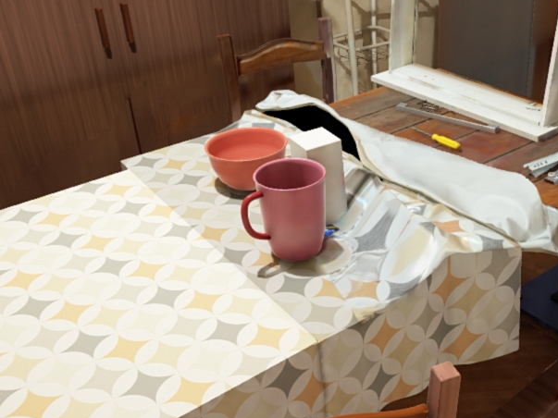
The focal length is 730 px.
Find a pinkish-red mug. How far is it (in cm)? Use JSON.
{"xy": [304, 208], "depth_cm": 122.3}
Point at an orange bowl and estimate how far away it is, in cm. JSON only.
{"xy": [228, 157], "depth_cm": 158.8}
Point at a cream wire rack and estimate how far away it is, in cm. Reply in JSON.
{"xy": [352, 42], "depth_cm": 307.8}
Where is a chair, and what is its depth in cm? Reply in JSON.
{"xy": [268, 53], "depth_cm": 218.8}
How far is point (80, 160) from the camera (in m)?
2.334
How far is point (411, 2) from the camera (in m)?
1.992
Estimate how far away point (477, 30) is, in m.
3.339
